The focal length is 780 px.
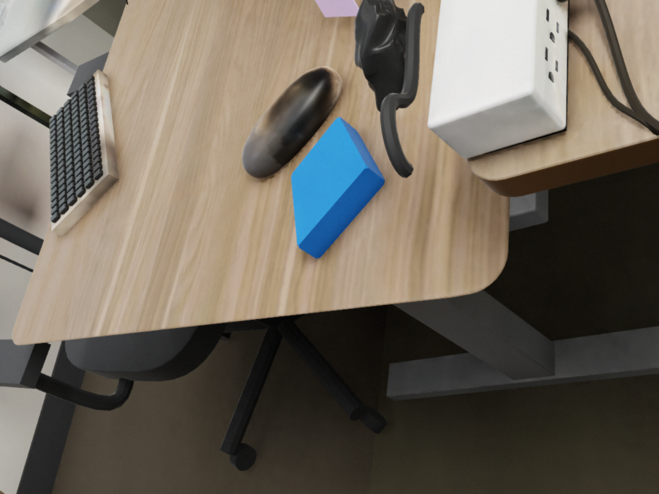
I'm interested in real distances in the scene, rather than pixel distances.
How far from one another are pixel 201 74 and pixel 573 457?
850mm

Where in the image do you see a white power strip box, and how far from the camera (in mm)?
(504,99), 442 mm

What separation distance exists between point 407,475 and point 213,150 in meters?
0.814

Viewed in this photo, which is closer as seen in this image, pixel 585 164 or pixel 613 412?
pixel 585 164

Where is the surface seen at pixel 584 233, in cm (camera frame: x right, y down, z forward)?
(47.6, -2.5, 145.0)

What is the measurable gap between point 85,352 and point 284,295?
0.865 metres

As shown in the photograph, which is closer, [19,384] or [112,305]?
[112,305]

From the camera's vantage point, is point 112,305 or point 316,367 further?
point 316,367

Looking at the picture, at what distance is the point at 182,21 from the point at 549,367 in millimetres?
825

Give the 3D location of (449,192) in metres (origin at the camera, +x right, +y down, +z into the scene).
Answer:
(0.103, -0.047, 0.667)

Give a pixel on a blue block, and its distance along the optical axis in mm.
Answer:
[346, 175], 718 mm

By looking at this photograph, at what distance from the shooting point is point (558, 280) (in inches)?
56.82

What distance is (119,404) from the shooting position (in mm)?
1423

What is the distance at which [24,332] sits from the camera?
108.1cm

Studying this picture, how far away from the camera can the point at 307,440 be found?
168.3cm

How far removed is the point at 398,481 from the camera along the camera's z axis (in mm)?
1485

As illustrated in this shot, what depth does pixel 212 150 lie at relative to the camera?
3.141 ft

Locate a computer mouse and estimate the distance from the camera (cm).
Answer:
(313,88), 81.4 cm

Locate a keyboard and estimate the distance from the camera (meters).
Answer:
[87,156], 1.135 meters

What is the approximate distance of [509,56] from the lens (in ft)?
1.487

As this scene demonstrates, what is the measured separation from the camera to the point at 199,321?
824 millimetres
